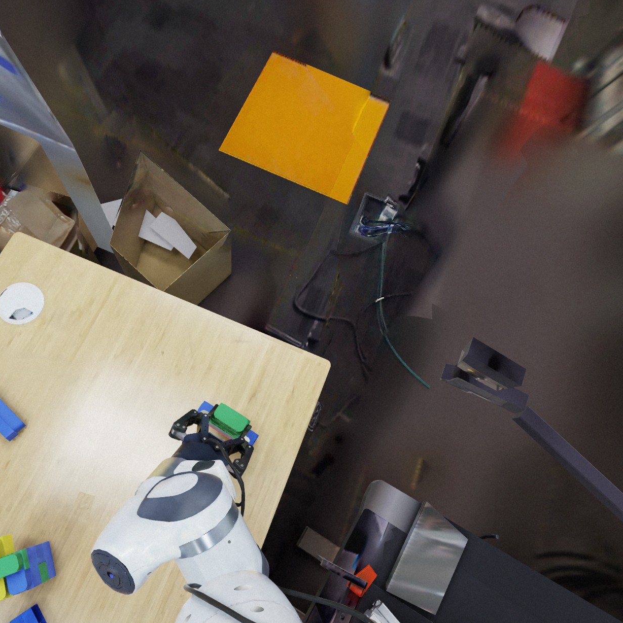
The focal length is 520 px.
How far away from the viewer does the spot at pixel (x=604, y=392) sit? approx. 2.08 metres
Estimate depth: the grommet cap at pixel (x=16, y=299). approx. 1.09 metres
Pick the nearer of the blue block at pixel (x=8, y=421) and the open carton at pixel (x=144, y=247). the blue block
The silver-grey panel at pixel (x=429, y=542) or the spot at pixel (x=599, y=263): which one is nearer the camera? the silver-grey panel at pixel (x=429, y=542)
What's the depth of the spot at pixel (x=156, y=128) in this frame? approx. 2.16 metres
